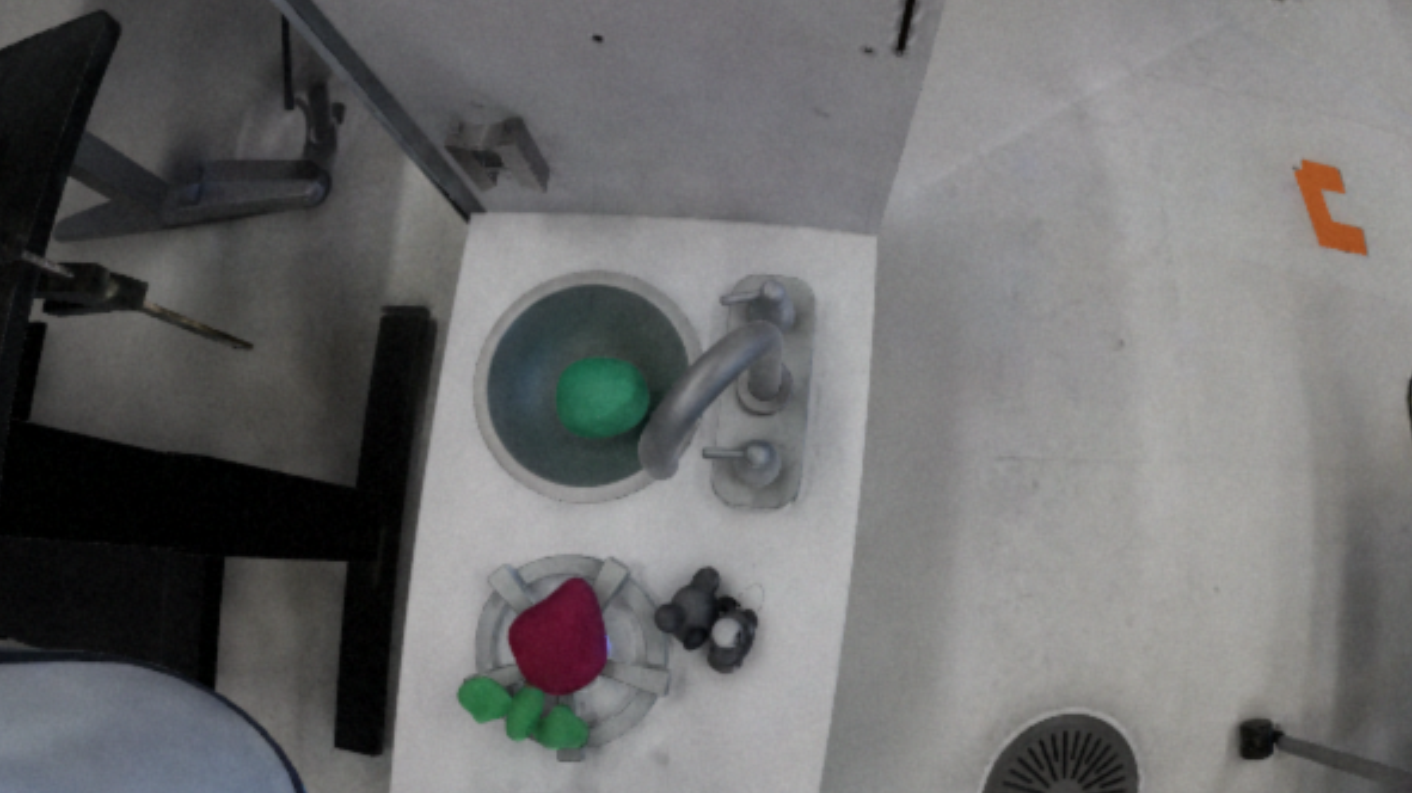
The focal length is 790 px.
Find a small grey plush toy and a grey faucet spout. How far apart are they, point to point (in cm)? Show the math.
Small grey plush toy: pixel (701, 619), depth ≈ 47.7 cm
Grey faucet spout: pixel (713, 378), depth ≈ 35.6 cm
Offset in the image plane ≈ 13.3 cm
Depth offset = 47.7 − 35.6 = 12.1 cm
Distance = √(offset in the image plane² + depth offset²) = √(13.3² + 12.1²) = 18.0 cm
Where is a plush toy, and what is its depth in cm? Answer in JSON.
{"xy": [560, 626], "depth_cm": 45.7}
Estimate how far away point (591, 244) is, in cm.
55.0
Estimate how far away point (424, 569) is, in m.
0.54
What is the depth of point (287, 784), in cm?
14.8
